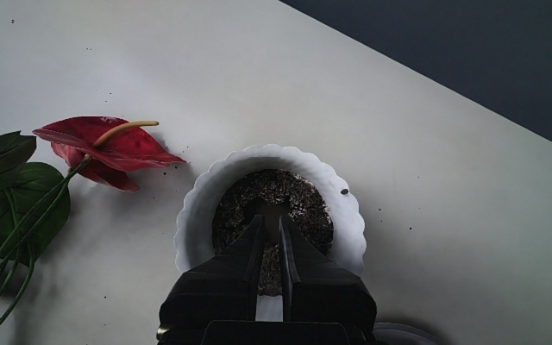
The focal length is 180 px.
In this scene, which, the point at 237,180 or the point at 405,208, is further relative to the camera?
the point at 405,208

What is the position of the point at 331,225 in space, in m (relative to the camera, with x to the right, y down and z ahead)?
(0.045, 0.043, 0.142)

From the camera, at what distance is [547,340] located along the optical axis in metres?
0.190

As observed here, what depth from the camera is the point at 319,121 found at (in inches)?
8.42

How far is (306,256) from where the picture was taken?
0.070 metres

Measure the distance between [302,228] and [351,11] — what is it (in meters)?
0.641

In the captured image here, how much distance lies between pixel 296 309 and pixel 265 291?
0.101 meters

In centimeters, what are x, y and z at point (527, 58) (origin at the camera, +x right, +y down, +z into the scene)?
(55.4, -25.2, 38.9)

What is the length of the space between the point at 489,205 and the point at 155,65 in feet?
1.421

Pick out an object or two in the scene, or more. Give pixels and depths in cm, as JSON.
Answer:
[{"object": "artificial anthurium plant", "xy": [21, 209], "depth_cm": 17.2}, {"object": "dark brown soil", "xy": [217, 218], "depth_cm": 14.8}, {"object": "white pot", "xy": [354, 241], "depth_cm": 11.8}]

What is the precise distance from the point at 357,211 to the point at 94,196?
27.3cm

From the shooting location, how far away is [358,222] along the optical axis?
117 mm

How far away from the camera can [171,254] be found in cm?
19.4

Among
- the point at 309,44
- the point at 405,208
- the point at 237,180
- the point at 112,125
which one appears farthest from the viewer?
the point at 309,44

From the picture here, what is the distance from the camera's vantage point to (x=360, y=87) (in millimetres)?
219

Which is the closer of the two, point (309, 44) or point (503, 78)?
point (309, 44)

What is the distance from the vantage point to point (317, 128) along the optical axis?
213 millimetres

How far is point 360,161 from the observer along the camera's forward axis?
209 mm
